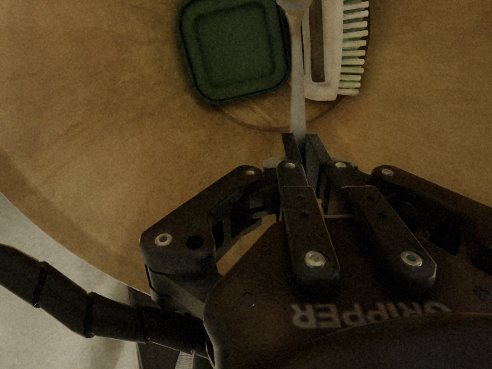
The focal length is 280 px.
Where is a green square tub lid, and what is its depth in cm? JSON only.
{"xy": [252, 42], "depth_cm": 23.3}
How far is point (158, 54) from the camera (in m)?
0.215
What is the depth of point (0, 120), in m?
0.126
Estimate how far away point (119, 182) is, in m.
0.172
